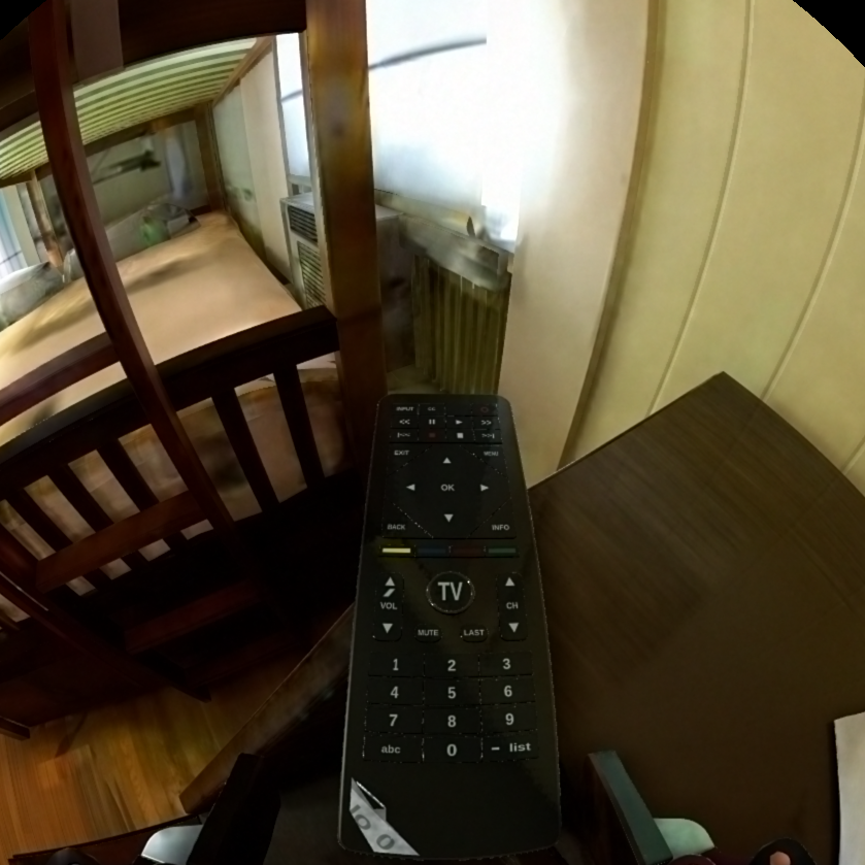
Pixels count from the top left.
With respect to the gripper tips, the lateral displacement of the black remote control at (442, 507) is 0.5 cm right.
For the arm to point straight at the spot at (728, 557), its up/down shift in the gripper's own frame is 3.6 cm up.
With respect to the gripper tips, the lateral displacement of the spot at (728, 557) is 12.8 cm right.
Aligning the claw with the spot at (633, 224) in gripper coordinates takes 17.0 cm right and 25.5 cm up.
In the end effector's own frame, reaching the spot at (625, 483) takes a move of 8.8 cm right, 6.4 cm up and 8.3 cm forward.
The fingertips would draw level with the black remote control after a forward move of 4.5 cm.
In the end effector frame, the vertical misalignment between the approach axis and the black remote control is 6.2 cm up.
